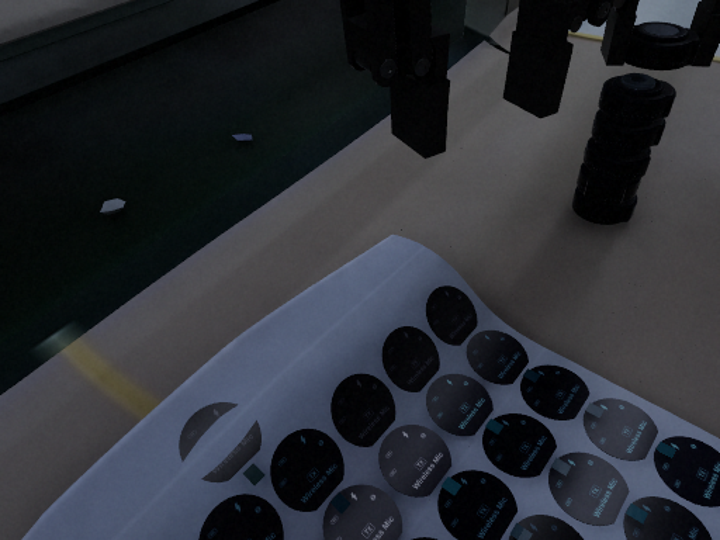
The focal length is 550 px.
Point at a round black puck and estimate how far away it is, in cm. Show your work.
Position in the image: (679, 48)
Edge pixels: (630, 39), (696, 55)
Apparent span = √((696 − 630)² + (55 − 39)²) = 68 px
True span ≈ 2.8 cm
Distance = focal length × true span / apparent span = 550 × 2.8 / 68 = 22.6 cm
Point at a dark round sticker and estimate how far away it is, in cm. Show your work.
Position in the image: (231, 468)
Edge pixels: (230, 451), (260, 479)
Apparent span = √((260 − 230)² + (479 − 451)²) = 41 px
True span ≈ 1.3 cm
Distance = focal length × true span / apparent span = 550 × 1.3 / 41 = 17.4 cm
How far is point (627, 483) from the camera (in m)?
0.18
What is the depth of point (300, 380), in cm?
18.8
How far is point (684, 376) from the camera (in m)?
0.21
